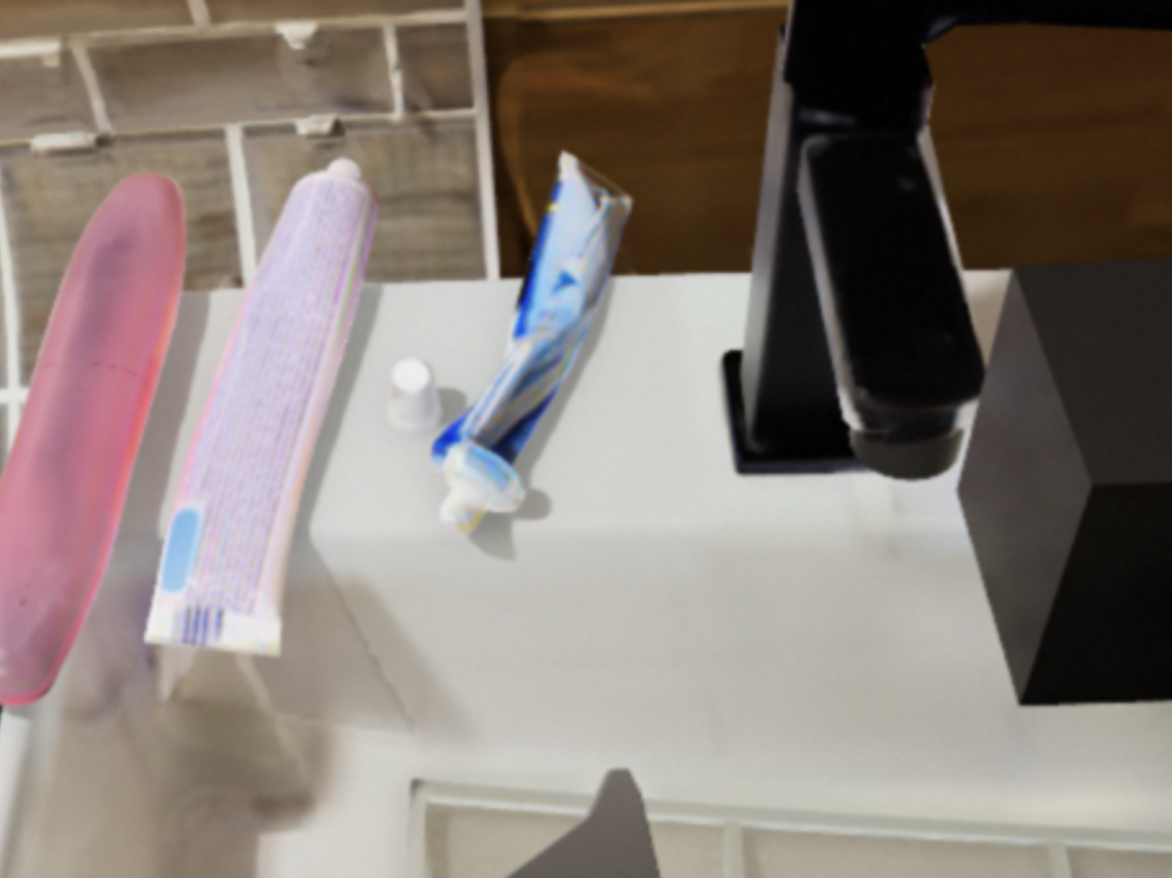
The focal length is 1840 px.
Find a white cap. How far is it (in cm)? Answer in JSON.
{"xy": [413, 390], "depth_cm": 50.7}
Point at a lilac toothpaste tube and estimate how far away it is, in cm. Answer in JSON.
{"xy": [253, 516], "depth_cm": 49.7}
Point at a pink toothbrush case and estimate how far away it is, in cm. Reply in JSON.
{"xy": [27, 632], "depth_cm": 46.1}
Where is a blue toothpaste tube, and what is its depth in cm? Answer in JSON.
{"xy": [500, 410], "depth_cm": 50.3}
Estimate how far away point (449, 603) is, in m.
0.514
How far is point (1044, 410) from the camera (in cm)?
12.8
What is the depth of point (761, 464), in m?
0.500
